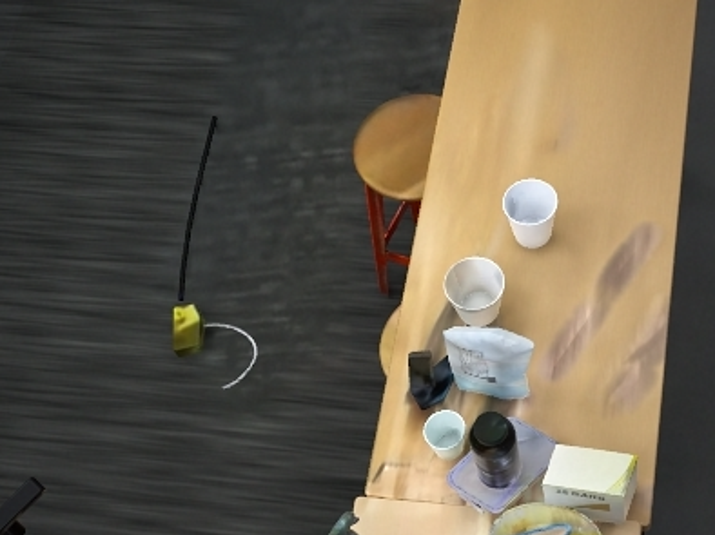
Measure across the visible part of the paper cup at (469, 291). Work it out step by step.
Actual size ~ 13.2 cm
Endpoints: (444, 291), (502, 291)
Apparent size = 502 - 444 = 58 px
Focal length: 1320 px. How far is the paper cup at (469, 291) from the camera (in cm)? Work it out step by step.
Depth = focal length * actual size / apparent size = 1320 * 13.2 / 58 = 300.4 cm
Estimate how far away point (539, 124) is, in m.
3.185
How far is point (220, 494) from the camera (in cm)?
390.1
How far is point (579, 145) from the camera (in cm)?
314.2
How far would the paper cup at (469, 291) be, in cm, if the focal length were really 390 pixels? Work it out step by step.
Depth = focal length * actual size / apparent size = 390 * 13.2 / 58 = 88.8 cm
